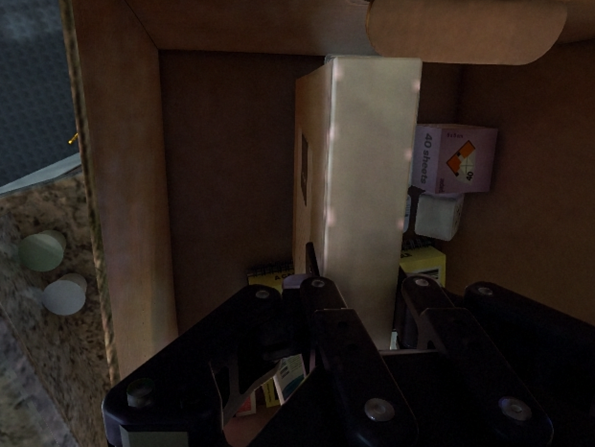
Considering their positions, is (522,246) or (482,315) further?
(522,246)

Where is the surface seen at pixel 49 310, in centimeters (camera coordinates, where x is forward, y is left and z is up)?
(34.2, 22.1, -7.6)

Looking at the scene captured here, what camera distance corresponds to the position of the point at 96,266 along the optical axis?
113mm

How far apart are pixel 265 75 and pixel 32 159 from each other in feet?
3.327

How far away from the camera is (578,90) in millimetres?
284

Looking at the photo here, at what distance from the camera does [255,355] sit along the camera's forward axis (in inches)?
4.73

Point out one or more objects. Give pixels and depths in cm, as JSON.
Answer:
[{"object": "small white cube", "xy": [436, 219], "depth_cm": 38.7}, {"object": "small white cylinder", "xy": [64, 294], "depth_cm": 34.1}, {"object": "lilac box", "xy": [472, 156], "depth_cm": 35.9}, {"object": "flat brown parcel", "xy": [339, 102], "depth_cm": 11.0}]

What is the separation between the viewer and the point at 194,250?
38.2cm

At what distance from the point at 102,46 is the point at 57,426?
0.294m

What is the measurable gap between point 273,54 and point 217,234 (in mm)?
179

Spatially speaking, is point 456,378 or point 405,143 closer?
point 456,378

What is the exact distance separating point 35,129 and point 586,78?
4.001 feet

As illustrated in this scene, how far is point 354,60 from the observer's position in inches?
4.20

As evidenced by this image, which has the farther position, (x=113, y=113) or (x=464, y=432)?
(x=113, y=113)

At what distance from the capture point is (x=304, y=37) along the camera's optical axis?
27.0 centimetres

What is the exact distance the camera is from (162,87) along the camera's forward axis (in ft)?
1.086

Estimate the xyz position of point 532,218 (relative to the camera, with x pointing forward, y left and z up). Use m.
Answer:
(0.336, -0.204, 0.006)

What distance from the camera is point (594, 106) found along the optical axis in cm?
27.4
